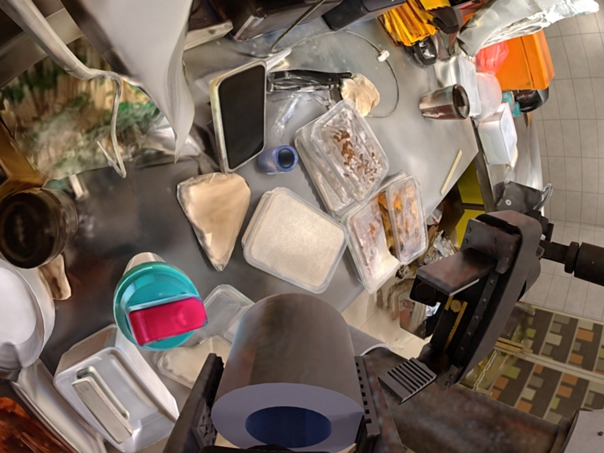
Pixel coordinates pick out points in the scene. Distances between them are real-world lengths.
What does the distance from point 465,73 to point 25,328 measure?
1.053 meters

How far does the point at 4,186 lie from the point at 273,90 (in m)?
0.390

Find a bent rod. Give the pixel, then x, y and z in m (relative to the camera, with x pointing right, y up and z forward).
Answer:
(61, 57), at (-0.049, 0.034, 0.036)

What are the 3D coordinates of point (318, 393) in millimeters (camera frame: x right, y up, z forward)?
(5, -50, 77)

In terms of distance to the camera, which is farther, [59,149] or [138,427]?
[138,427]

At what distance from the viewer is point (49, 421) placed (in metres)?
0.171

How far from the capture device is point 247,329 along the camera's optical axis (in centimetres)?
10.8

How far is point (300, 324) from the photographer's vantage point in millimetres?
103

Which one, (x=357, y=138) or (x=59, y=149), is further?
(x=357, y=138)

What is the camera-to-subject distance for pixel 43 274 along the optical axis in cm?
25.7

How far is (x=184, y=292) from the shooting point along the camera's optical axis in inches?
10.00

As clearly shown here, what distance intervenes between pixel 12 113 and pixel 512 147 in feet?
4.467

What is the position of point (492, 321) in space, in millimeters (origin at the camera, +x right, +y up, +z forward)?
(141, -70, 172)

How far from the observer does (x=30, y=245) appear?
0.186m

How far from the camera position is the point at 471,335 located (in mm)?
179

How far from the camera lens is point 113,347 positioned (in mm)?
257

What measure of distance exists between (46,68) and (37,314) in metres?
0.291

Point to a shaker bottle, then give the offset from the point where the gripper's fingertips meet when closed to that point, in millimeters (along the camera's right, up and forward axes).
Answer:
[151, 321], offset (-130, -21, 114)

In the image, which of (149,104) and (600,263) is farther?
(600,263)
